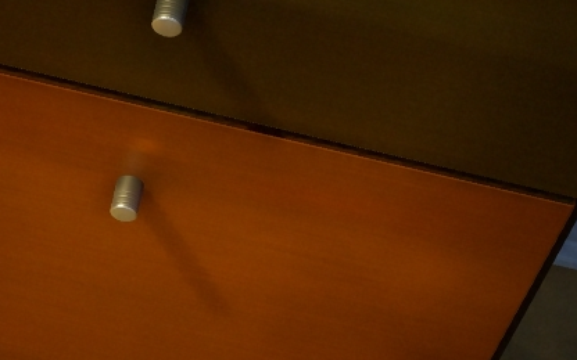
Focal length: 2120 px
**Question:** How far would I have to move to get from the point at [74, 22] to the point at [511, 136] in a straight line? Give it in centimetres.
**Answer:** 17.2

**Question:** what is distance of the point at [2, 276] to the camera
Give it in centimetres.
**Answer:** 94.6

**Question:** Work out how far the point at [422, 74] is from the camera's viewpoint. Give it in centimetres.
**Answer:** 79.0

